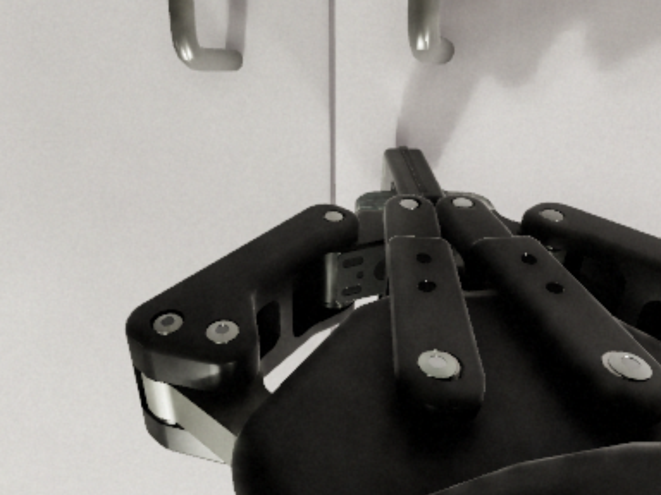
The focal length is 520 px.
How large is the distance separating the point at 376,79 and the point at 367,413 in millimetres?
122

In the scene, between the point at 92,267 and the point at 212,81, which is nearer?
the point at 212,81

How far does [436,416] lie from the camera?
0.240 ft

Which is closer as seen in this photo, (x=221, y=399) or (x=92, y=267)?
(x=221, y=399)

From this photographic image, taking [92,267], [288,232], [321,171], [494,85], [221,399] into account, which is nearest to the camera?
[221,399]

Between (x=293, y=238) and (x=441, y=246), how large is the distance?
31mm

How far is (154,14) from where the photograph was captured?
0.193m

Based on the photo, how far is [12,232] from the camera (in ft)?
0.850

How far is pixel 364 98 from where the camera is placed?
17.3 cm

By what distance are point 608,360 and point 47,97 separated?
0.238 m

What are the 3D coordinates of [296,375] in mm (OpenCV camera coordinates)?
(-6, 20, 84)

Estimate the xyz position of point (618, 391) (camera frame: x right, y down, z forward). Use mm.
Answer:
(38, 19, 74)

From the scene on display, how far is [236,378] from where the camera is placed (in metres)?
0.086

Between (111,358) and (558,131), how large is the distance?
223 mm

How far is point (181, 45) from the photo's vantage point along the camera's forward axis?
0.512ft

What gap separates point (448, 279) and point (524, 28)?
0.313ft

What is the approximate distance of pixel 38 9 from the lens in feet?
0.693

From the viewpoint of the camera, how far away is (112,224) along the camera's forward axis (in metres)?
0.232

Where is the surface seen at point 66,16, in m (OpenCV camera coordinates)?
(-0.112, -0.098, 0.207)

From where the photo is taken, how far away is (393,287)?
9.3 cm

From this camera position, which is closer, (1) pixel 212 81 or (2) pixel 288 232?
(2) pixel 288 232

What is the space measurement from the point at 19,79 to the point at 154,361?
20.6 cm

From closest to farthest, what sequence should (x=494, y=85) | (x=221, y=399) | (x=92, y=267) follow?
(x=221, y=399) < (x=494, y=85) < (x=92, y=267)
